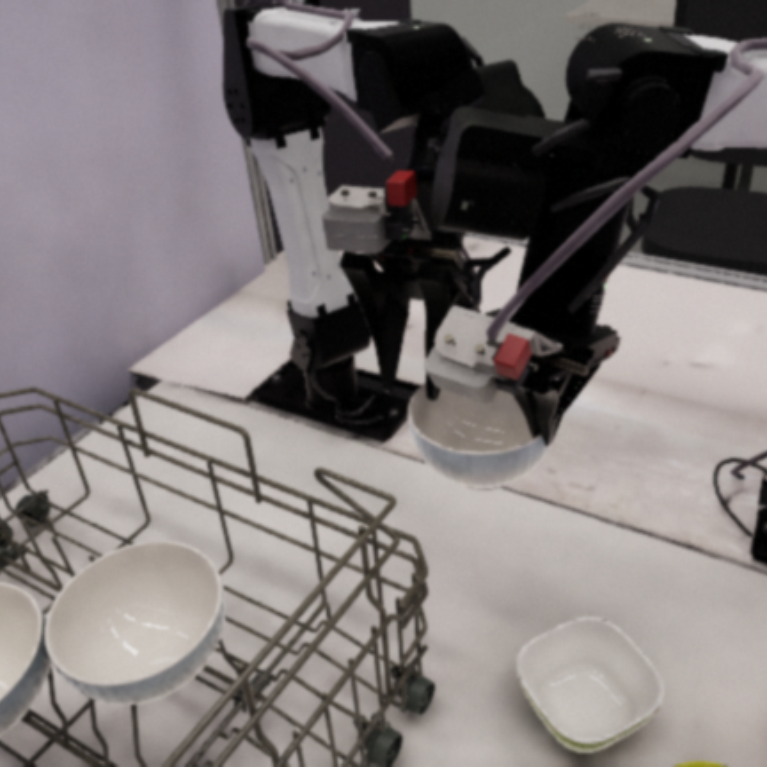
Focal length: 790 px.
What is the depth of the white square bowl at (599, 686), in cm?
62.1
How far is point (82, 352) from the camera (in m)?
1.011
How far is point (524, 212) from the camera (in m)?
0.480
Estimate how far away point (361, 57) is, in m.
0.601
